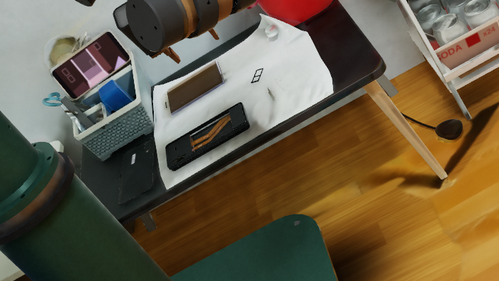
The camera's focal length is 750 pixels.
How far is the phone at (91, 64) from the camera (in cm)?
167.8
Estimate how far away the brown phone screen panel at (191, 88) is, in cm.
164.8
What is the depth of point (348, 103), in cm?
192.2
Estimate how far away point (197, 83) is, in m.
1.659
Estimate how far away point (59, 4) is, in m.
1.687
